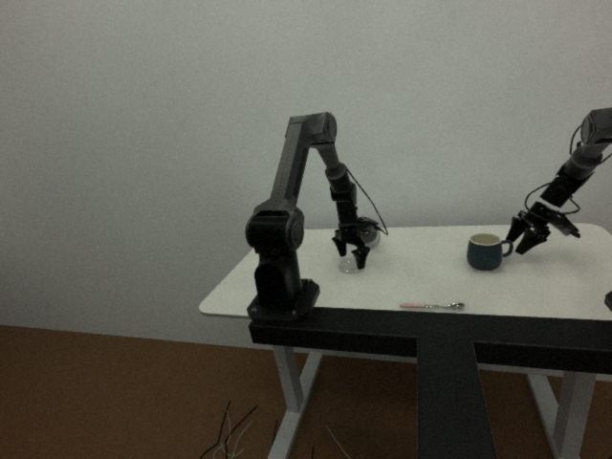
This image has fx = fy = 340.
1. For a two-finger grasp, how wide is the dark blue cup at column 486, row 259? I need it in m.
Edge to edge, the dark blue cup at column 486, row 259 spans 0.118 m.
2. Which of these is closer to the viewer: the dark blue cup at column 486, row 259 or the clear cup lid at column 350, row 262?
From the camera's viewpoint, the closer of the dark blue cup at column 486, row 259 and the clear cup lid at column 350, row 262 is the dark blue cup.
